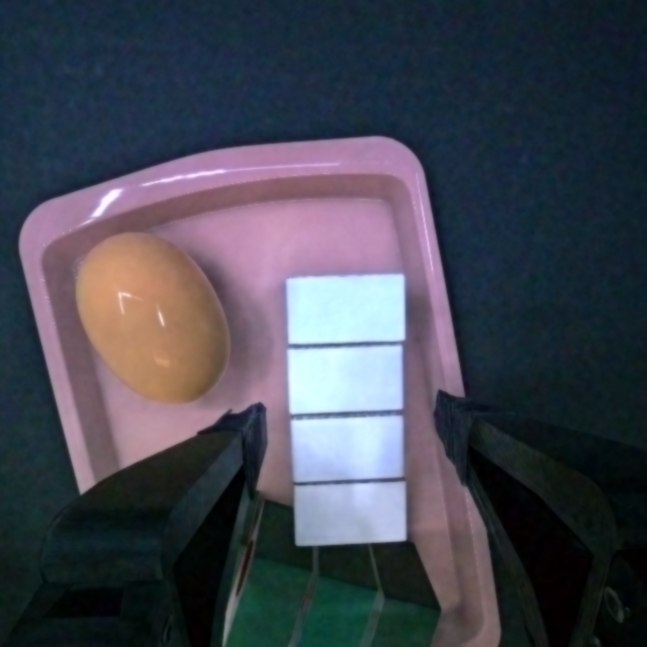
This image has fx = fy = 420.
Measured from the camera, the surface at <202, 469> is 8.7 centimeters away.
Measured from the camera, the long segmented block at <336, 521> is 13.7 centimeters away.
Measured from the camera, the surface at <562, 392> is 17.6 centimeters away.
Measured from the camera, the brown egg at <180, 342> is 12.7 centimeters away.
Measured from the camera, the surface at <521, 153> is 16.6 centimeters away.
